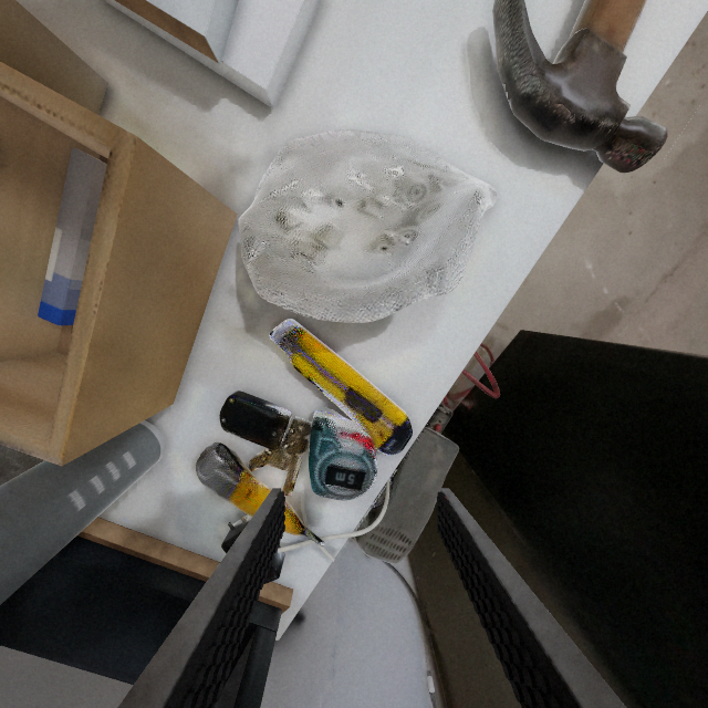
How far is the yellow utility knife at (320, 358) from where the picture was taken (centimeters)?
17.9

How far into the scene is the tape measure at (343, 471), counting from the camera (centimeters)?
18.4

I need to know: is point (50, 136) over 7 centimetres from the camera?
yes

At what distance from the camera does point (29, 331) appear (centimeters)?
16.0

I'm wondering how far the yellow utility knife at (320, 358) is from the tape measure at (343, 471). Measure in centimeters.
9.4

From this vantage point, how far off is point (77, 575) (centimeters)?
19.9

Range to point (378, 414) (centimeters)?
18.9

